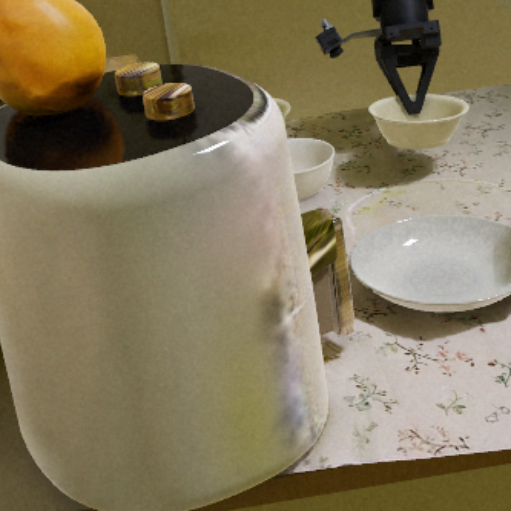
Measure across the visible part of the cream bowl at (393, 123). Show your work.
Actual size ≈ 9.3 cm
Opposite edges: (375, 121), (460, 121)
Size in the image = 460 − 375 = 85 px
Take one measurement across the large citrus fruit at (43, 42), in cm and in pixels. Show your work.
Actual size ≈ 8.8 cm
Opposite edges: (0, 99), (76, 1)
Size in the image = √((76 − 0)² + (99 − 1)²) = 124 px
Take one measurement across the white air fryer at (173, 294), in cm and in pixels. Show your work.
Actual size ≈ 31.9 cm
Opposite edges: (120, 67), (221, 499)
Size in the image = √((221 − 120)² + (499 − 67)²) = 444 px
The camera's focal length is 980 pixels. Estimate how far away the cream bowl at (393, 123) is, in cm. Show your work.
Distance from the camera = focal length × actual size / size in the image = 980 × 9.3 / 85 = 107.2 cm
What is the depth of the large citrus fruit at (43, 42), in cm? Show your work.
Distance from the camera = focal length × actual size / size in the image = 980 × 8.8 / 124 = 69.5 cm
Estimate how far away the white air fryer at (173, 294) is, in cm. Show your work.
Distance from the camera = focal length × actual size / size in the image = 980 × 31.9 / 444 = 70.4 cm
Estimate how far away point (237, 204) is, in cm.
62.9
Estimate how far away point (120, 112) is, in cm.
69.1
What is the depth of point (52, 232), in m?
0.612
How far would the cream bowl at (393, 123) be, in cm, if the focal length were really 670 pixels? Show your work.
Distance from the camera = focal length × actual size / size in the image = 670 × 9.3 / 85 = 73.3 cm
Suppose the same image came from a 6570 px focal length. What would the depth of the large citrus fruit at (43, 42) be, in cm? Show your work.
Distance from the camera = focal length × actual size / size in the image = 6570 × 8.8 / 124 = 466.3 cm
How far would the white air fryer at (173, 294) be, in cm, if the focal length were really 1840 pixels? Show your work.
Distance from the camera = focal length × actual size / size in the image = 1840 × 31.9 / 444 = 132.2 cm
